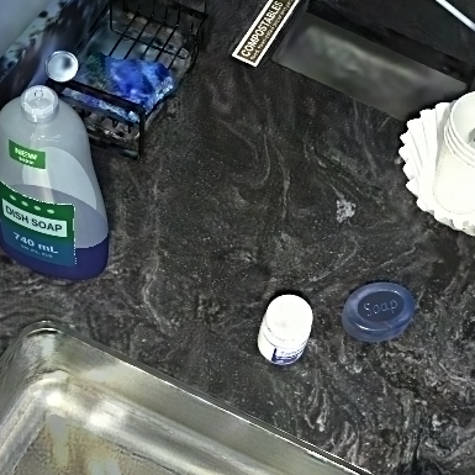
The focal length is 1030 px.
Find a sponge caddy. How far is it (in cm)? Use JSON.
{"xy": [137, 109], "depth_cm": 105.9}
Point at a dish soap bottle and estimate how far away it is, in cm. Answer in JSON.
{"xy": [59, 191], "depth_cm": 89.4}
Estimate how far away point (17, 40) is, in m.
1.07
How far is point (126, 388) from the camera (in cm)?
105.0
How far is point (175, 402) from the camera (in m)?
1.03
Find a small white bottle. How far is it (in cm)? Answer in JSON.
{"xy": [275, 344], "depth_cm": 98.6}
